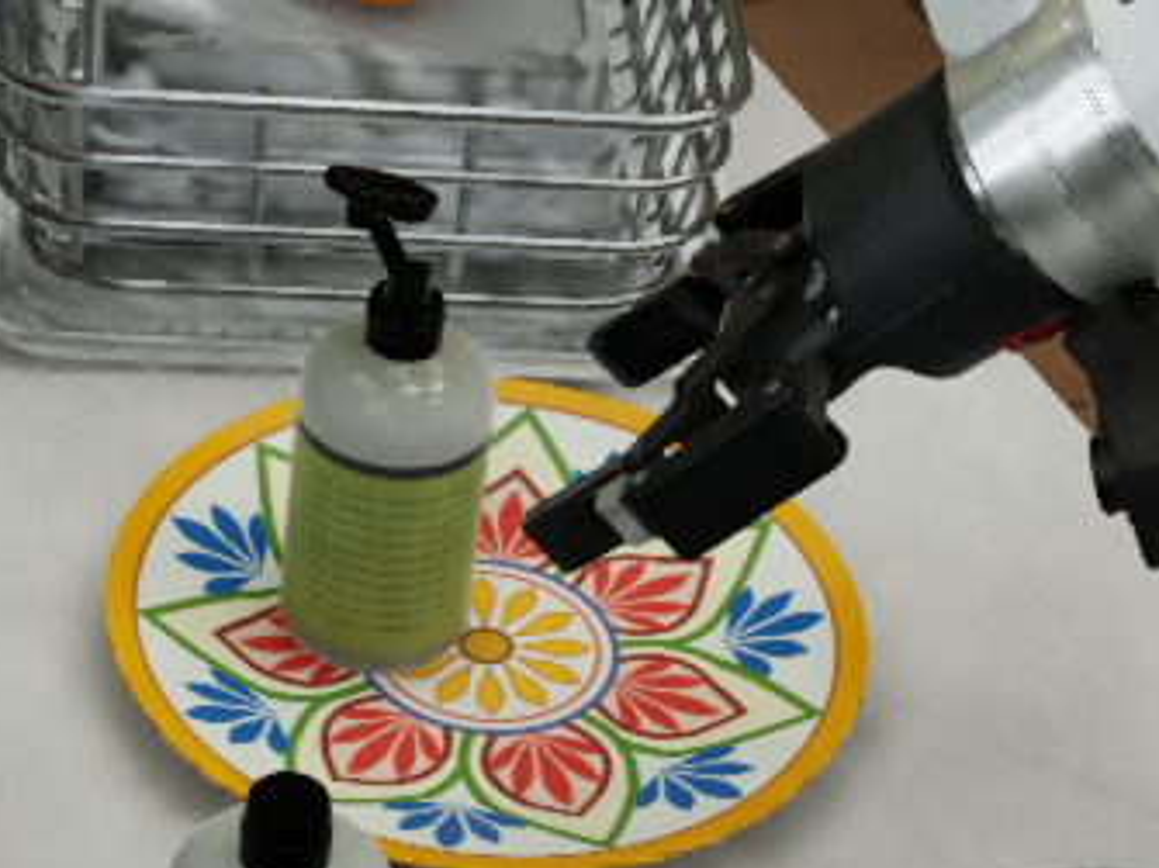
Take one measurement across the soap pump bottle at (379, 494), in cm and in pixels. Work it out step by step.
Physical span ≈ 6.8 cm
Endpoints: (287, 484), (483, 506)
Apparent span = √((483 - 287)² + (506 - 484)²) = 197 px
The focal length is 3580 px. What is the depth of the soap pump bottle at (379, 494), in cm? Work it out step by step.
Distance = focal length · physical span / apparent span = 3580 · 6.8 / 197 = 123.6 cm
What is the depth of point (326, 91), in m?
1.397
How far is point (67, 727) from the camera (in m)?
1.244
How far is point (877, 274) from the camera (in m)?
0.961
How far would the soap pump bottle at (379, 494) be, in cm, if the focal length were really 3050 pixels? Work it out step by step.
Distance = focal length · physical span / apparent span = 3050 · 6.8 / 197 = 105.3 cm
